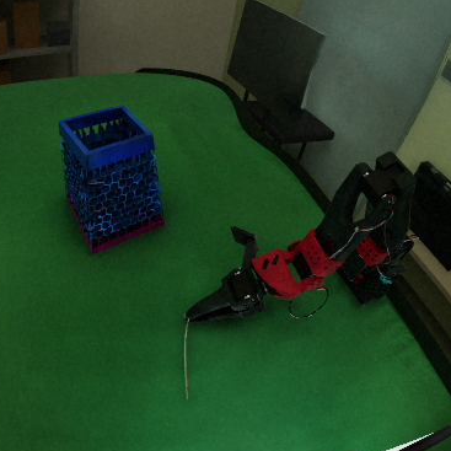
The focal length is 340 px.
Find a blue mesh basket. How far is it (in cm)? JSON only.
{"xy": [98, 167], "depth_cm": 40.8}
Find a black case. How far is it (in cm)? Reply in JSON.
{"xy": [447, 232], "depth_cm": 112.8}
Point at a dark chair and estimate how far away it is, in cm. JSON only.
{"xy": [290, 46], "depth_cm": 143.1}
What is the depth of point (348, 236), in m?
0.34
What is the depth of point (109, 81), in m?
0.98
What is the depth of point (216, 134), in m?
0.80
